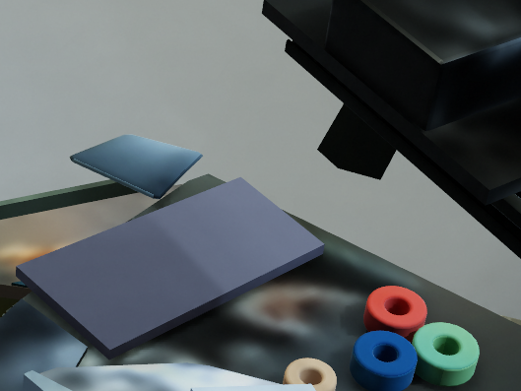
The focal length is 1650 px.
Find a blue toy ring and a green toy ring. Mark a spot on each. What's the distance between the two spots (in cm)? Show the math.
Blue toy ring: at (387, 363), depth: about 90.0 cm
Green toy ring: at (426, 342), depth: about 91.7 cm
Difference in the image plane: about 2.6 cm
Depth difference = 91.7 - 90.0 = 1.7 cm
Distance = sqrt(difference in the image plane^2 + depth difference^2) = sqrt(2.6^2 + 1.7^2) = 3.1 cm
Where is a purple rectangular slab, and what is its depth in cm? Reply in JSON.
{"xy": [151, 275], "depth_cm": 94.6}
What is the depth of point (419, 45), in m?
0.668
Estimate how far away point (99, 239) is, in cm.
96.4
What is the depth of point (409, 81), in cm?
67.9
